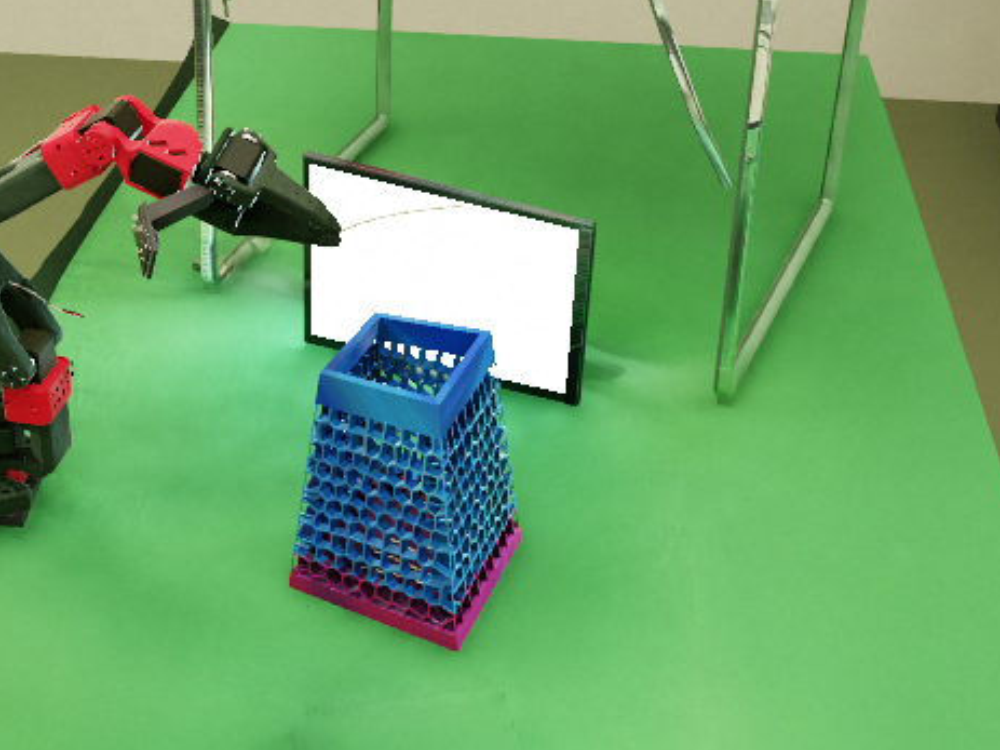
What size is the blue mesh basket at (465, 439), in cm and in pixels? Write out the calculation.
Physical size ≈ 21.5 cm
Edge pixels: (395, 626), (438, 322)
Size in pixels = √((438 − 395)² + (626 − 322)²) = 307 px
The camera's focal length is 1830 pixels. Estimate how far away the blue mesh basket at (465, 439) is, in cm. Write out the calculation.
Distance = focal length × physical size / size in pixels = 1830 × 21.5 / 307 = 128.2 cm
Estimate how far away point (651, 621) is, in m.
1.295
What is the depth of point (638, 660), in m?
1.261
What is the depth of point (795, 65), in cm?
208.2
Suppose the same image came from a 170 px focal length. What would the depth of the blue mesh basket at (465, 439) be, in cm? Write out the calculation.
Distance = focal length × physical size / size in pixels = 170 × 21.5 / 307 = 11.9 cm
